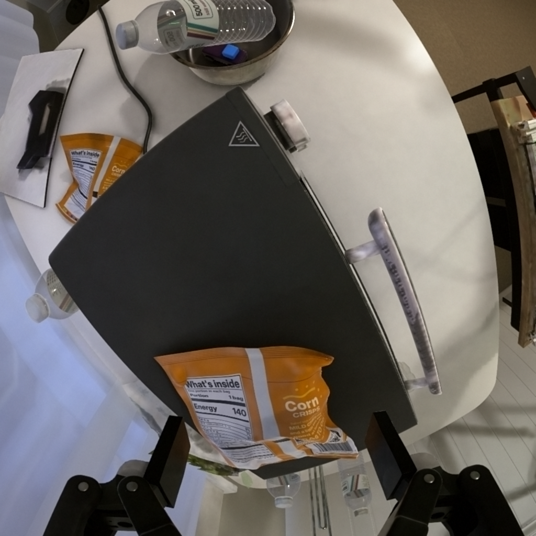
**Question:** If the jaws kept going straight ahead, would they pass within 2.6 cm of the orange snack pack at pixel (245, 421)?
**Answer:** no

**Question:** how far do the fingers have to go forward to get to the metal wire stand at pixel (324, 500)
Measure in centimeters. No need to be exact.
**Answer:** Around 15 cm to go.

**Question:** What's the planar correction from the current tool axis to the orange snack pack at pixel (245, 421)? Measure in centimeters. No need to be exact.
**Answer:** Move 2 cm to the left and 5 cm down.

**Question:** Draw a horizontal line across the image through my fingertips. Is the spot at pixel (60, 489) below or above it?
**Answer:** The spot at pixel (60, 489) appears below the fingertips in the image.

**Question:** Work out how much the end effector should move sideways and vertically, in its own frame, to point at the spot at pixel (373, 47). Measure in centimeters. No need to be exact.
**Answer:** The alignment correction needed for the spot at pixel (373, 47) in gripper coordinates is 15 cm to the right and 35 cm up.

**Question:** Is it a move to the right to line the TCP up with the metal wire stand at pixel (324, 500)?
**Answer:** yes

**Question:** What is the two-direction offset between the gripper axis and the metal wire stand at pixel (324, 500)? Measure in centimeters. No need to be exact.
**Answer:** The sideways and vertical offset from the gripper's axis to the metal wire stand at pixel (324, 500) is 10 cm to the right and 39 cm down.

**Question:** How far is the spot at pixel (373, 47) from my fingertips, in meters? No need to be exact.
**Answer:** About 0.45 m.

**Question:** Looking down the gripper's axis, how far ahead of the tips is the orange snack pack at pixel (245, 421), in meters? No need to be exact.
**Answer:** 0.04 m.

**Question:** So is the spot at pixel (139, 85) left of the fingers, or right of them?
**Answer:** Pretty sure it's left.

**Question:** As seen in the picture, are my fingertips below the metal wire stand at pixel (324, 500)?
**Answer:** No.

